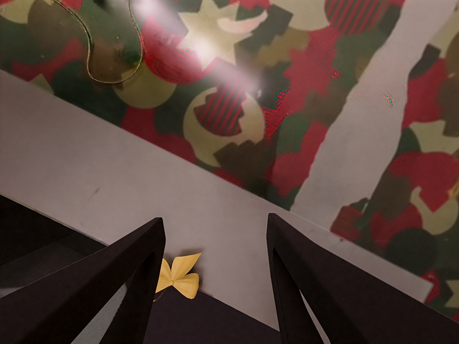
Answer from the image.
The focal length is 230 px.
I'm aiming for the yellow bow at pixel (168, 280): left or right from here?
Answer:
left
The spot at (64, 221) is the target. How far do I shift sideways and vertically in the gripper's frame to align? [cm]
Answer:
11.4 centimetres left, then 4.0 centimetres down
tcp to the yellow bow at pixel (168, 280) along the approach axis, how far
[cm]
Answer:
3.0 centimetres
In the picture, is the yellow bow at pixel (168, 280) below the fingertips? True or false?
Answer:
true
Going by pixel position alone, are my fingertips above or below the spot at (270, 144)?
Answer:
below
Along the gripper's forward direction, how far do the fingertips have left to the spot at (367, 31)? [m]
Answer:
0.109 metres
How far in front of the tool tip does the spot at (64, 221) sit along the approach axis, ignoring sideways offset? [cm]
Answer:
5.3 centimetres
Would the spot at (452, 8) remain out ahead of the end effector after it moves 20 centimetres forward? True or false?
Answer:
false
